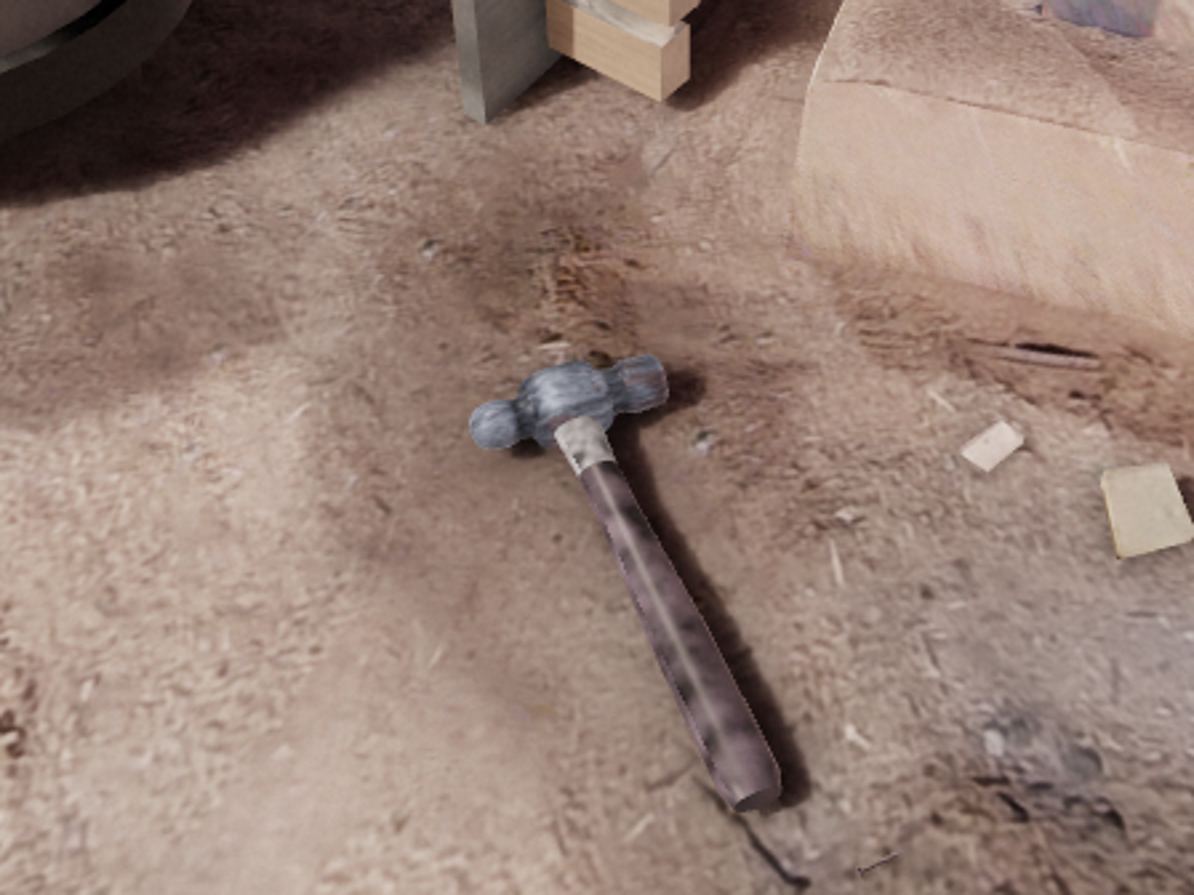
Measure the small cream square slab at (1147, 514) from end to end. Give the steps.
Physical span ≈ 3.9 cm
Endpoints: (1135, 466), (1156, 548)
Apparent span = √((1156 - 1135)² + (548 - 466)²) = 85 px
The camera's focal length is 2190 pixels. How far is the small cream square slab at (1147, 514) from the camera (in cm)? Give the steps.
Distance from the camera = focal length × physical span / apparent span = 2190 × 3.9 / 85 = 100.5 cm
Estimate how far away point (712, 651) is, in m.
0.95
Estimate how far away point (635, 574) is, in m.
0.97
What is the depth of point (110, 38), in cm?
109.3
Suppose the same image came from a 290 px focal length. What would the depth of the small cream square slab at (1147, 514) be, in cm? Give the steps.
Distance from the camera = focal length × physical span / apparent span = 290 × 3.9 / 85 = 13.3 cm
